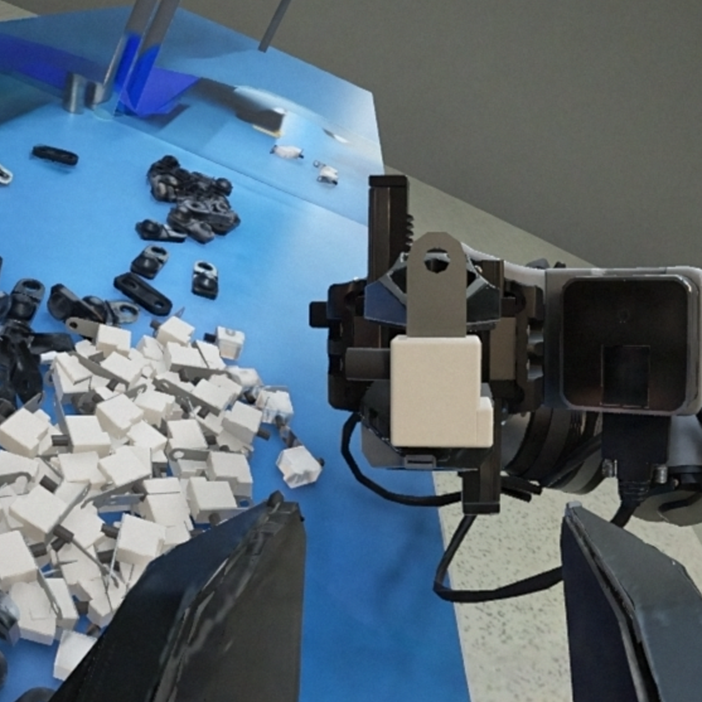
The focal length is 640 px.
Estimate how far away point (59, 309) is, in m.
0.311
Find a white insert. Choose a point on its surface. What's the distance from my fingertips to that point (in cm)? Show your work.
Where the fingertips would meet: at (427, 517), depth ≈ 7.7 cm
White insert: at (430, 352), depth ≈ 9.8 cm
Ahead = object depth - fingertip depth = 9.8 - 7.7 = 2.1 cm
Right of the fingertips ≈ 0.0 cm
Down from the fingertips ≈ -1.9 cm
Straight-line distance = √(ahead² + right² + down²) = √(2.1² + 0.0² + (-1.9)²) = 2.8 cm
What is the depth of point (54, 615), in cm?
17.1
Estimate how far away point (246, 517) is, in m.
0.069
